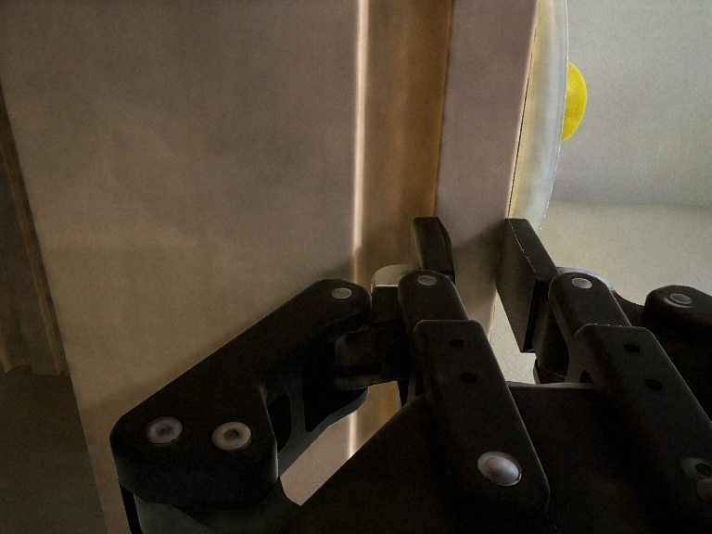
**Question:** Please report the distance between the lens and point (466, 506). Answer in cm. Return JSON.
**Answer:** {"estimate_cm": 7.0}

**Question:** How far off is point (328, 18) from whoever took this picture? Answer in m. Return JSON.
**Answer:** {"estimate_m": 0.143}

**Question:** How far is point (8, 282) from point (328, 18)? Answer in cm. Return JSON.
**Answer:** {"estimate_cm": 39.0}

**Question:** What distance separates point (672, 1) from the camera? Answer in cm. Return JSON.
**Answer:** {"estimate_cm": 101.5}

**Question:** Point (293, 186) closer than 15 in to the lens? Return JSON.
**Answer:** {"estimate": true}

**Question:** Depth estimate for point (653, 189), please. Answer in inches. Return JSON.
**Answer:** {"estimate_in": 45.9}

